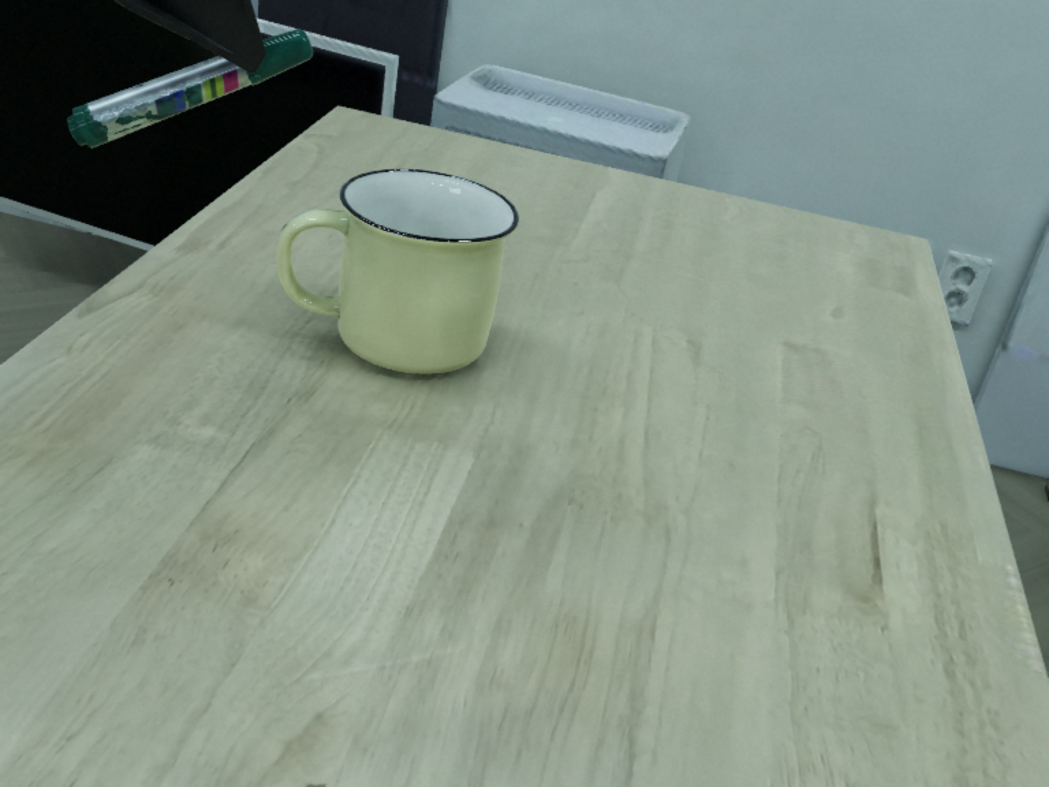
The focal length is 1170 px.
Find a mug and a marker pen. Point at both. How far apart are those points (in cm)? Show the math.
Mug: pixel (389, 271), depth ~ 60.1 cm
Marker pen: pixel (196, 84), depth ~ 54.7 cm
Difference in the image plane ~ 11.8 cm
Depth difference = 60.1 - 54.7 = 5.4 cm
Straight-line distance = sqrt(difference in the image plane**2 + depth difference**2) = sqrt(11.8**2 + 5.4**2) = 13.0 cm
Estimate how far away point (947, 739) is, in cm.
46.2
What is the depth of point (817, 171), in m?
1.927
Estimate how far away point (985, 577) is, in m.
0.562
